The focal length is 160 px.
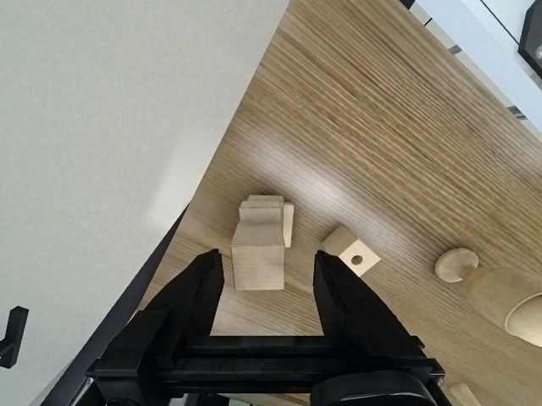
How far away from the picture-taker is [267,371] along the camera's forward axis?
4.6 centimetres

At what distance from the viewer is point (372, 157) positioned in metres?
0.140

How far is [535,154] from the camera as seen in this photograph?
142 mm

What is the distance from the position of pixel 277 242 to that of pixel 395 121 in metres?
0.139

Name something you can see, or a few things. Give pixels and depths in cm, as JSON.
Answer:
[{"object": "wooden egg cup", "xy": [502, 288], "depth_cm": 12.6}, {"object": "wooden cube", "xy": [254, 243], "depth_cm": 8.7}, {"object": "wooden block", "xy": [266, 209], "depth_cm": 11.0}]

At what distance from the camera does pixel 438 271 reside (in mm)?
174

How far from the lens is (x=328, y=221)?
0.158 m

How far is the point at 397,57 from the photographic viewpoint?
0.390ft

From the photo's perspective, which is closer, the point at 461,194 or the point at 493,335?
the point at 461,194

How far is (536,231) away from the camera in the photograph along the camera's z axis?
0.544ft

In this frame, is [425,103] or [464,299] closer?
[425,103]

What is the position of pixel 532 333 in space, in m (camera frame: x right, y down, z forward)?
(0.181, 0.090, 0.112)

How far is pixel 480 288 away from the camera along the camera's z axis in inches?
5.35

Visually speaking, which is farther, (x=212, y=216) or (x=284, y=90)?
(x=212, y=216)

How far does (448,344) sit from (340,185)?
0.276 metres

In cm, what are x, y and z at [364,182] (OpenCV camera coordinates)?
(8.5, -1.9, 14.7)

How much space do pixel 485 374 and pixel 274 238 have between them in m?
0.413

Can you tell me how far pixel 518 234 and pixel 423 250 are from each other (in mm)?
95
